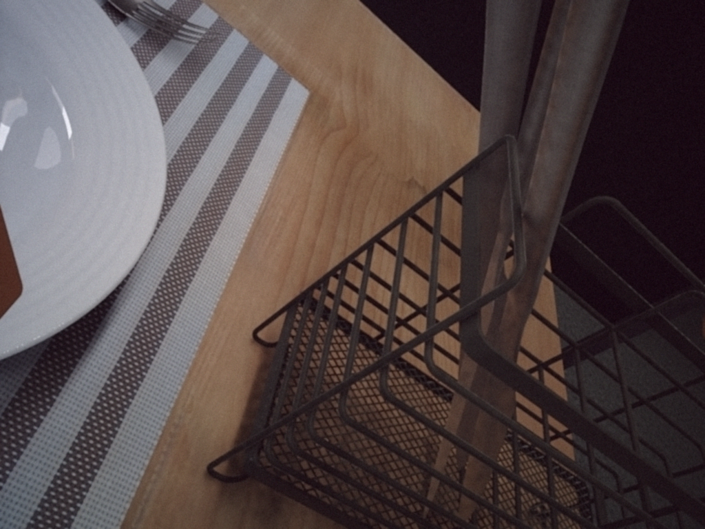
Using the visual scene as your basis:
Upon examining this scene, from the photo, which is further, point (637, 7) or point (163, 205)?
point (637, 7)

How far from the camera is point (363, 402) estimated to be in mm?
302

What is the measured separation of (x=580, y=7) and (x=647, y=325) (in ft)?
5.438

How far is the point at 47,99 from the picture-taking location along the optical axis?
0.235 m

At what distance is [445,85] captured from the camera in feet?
1.913

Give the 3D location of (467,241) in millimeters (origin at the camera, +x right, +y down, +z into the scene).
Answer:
(32, -6, 176)

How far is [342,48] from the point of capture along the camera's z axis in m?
0.480

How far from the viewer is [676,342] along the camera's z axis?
0.824ft

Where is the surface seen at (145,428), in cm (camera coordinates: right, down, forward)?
(-7.2, 5.7, 22.1)

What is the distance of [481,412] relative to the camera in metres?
0.212

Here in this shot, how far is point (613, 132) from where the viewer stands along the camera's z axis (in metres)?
1.724

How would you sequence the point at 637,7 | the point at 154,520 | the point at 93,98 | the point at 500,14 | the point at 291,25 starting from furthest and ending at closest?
1. the point at 637,7
2. the point at 291,25
3. the point at 93,98
4. the point at 154,520
5. the point at 500,14

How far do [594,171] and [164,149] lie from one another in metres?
1.764

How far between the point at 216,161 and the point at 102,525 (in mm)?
179

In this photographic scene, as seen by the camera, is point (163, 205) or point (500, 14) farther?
point (163, 205)

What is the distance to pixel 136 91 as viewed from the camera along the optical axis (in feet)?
0.817

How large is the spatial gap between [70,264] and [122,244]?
0.018 metres
